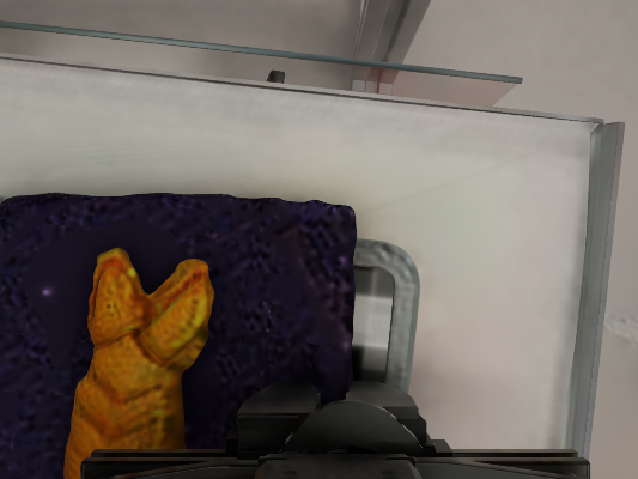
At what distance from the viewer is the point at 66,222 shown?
21.2cm

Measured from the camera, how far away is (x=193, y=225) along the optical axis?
21.3 cm

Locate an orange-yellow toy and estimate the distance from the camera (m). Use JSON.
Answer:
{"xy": [164, 335], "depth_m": 0.198}

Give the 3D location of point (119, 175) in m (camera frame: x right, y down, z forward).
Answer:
(-0.060, -0.019, 0.228)

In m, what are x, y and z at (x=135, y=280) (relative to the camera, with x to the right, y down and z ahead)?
(-0.049, 0.011, 0.205)

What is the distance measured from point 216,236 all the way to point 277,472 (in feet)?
0.325

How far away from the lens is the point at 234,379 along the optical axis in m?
0.210

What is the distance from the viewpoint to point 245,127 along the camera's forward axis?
229 millimetres

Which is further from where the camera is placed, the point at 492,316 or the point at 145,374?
the point at 492,316

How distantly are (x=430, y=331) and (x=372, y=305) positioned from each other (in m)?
0.019

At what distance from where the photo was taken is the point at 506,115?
0.754 feet

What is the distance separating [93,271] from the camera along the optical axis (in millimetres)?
212

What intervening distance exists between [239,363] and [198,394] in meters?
0.015

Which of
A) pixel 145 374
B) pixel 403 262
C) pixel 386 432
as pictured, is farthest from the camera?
pixel 403 262

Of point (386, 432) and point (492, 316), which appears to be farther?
point (492, 316)

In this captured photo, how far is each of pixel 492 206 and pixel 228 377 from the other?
92 millimetres

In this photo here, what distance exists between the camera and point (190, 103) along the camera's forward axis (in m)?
0.229

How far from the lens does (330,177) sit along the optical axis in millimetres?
229
